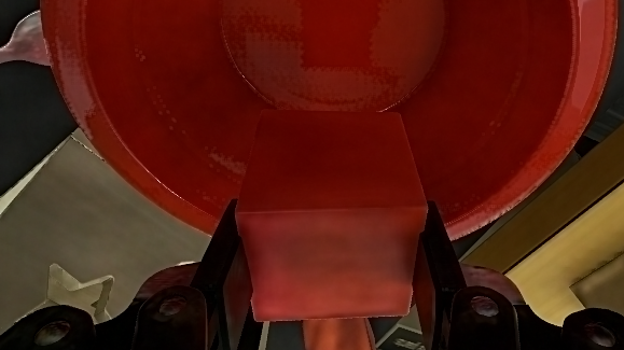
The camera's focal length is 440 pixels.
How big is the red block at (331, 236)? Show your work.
True size: about 6.1 cm
Endpoints: (331, 111), (331, 318)
Size in pixels = 318 - 111 = 207 px
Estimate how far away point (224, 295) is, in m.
0.09
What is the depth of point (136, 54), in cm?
15.1
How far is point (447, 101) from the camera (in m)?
0.19
